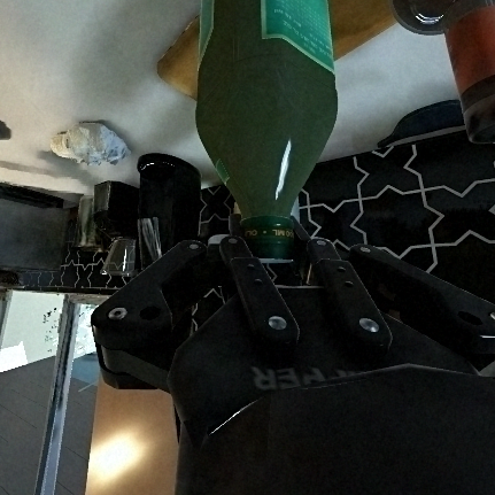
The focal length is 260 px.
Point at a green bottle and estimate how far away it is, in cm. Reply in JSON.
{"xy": [250, 38], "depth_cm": 13.3}
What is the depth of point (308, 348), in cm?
7.2
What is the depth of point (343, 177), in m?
0.594
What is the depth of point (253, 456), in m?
0.036
